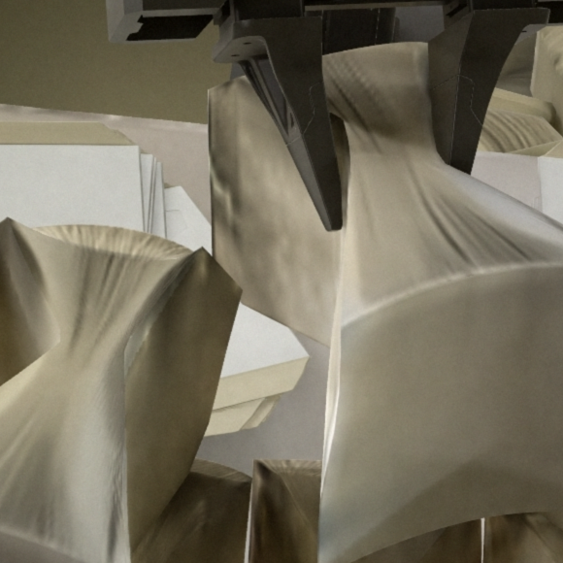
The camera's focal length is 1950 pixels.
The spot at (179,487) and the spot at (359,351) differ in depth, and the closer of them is the spot at (359,351).
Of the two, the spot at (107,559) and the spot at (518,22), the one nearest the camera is the spot at (107,559).
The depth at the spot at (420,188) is 0.650 m.
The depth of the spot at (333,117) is 0.690 m.
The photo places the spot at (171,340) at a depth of 0.672 m.
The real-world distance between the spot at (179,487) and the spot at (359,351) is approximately 0.152 m.
